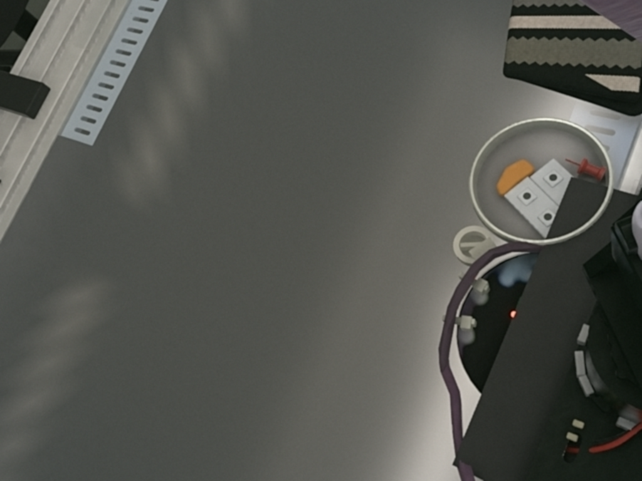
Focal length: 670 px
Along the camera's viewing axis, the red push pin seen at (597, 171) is 38.9 cm out.
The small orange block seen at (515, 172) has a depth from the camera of 40.8 cm.
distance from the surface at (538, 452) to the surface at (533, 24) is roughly 26.3 cm
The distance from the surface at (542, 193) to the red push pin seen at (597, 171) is 3.3 cm.
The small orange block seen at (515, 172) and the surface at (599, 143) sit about 4.9 cm from each other.
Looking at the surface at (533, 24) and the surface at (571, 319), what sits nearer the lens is the surface at (571, 319).
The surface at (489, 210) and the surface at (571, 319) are 8.3 cm apart.
